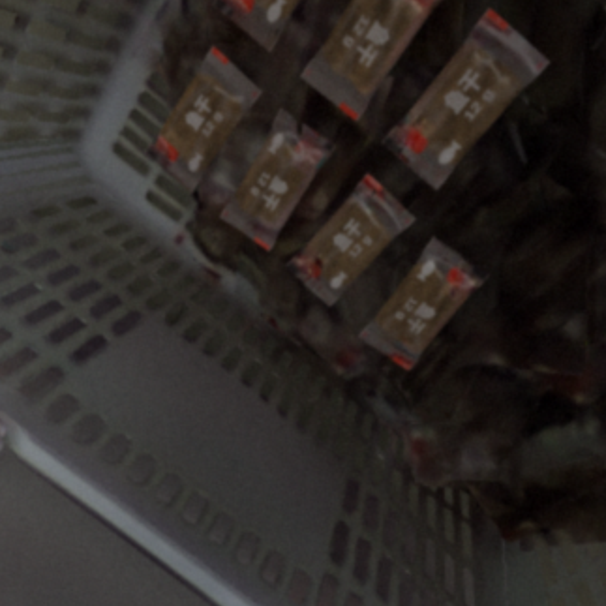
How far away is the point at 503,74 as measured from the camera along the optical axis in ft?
1.059

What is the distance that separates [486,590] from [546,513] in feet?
0.196

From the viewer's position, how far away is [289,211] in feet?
1.276

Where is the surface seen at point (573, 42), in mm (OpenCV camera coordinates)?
(120, -115, 316)

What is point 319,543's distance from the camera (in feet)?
1.019

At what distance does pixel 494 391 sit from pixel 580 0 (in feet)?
0.636

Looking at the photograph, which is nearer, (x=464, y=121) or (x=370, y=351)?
(x=464, y=121)

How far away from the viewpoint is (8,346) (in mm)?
284

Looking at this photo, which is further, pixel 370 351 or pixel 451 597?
pixel 370 351

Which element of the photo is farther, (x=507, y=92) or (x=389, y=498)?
(x=389, y=498)

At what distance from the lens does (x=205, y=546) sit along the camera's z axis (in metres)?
0.265

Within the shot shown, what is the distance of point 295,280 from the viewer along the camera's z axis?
0.411 meters

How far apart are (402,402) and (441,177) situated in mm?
143

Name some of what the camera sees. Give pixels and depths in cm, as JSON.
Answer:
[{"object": "brown snack", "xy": [400, 316], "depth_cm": 37.6}]

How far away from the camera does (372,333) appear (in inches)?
15.18

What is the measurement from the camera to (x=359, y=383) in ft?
1.415

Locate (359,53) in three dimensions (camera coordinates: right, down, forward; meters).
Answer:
(0.027, -0.123, 0.340)

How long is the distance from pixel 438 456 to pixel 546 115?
187 mm
